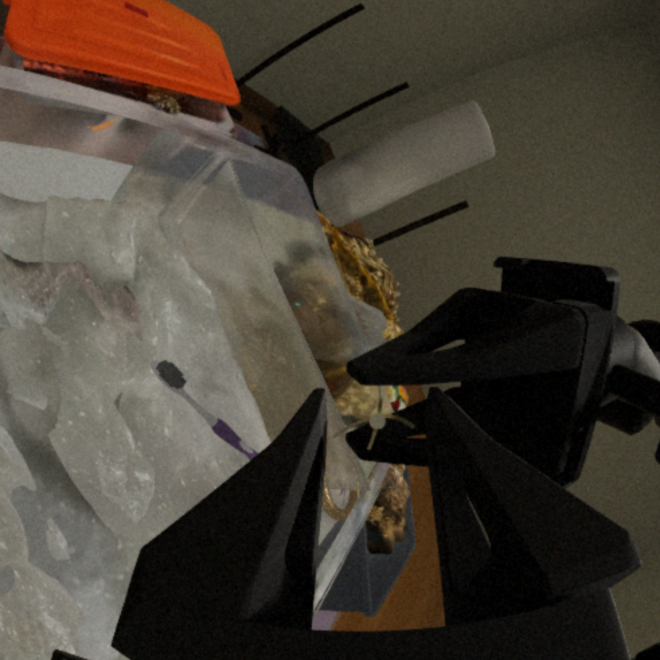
<question>is the orange box lid at 179,45 closer than 100 centimeters to the camera</question>
<answer>Yep</answer>
<question>The spot at 507,289 vs the black stand at 390,92, which is nearer the lens? Tell me briefly.</question>
<answer>Looks like the spot at 507,289.</answer>
<question>depth of the spot at 50,457
Tell me briefly.</question>
<answer>Approximately 16.3 centimeters.</answer>
